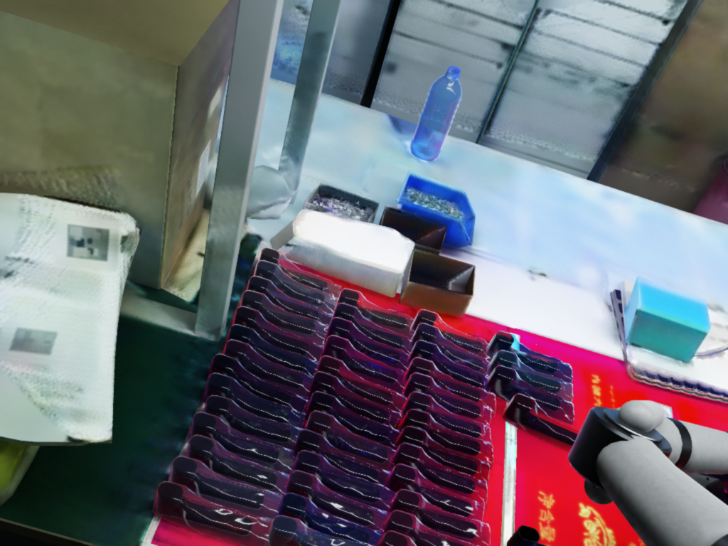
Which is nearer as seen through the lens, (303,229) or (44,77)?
(44,77)

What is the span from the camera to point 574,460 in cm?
76.9

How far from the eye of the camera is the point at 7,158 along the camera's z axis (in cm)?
115.8

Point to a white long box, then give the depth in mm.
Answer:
[381, 249], 1395 mm

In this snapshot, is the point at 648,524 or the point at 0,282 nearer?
the point at 648,524

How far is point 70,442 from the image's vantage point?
924 mm

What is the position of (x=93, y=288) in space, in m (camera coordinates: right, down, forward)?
(-0.384, 0.022, 1.052)

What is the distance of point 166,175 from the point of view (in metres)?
1.127

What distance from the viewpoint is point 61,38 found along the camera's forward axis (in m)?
1.002

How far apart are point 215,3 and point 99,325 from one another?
529mm

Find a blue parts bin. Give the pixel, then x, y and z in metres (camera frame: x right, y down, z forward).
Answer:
[456, 237], at (0.196, -0.076, 1.562)

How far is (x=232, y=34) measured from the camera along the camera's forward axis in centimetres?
127.0

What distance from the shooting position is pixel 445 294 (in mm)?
1396

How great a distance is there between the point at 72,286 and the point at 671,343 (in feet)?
3.596

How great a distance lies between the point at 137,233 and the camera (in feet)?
3.810

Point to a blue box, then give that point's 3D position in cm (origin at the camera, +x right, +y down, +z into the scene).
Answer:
(680,331), at (61.3, 11.3, 143.2)

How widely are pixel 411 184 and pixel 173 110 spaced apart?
2.253ft

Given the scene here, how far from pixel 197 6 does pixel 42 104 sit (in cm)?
27.4

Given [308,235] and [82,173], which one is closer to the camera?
[82,173]

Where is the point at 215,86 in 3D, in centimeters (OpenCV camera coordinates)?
(-25.3, -31.7, 125.7)
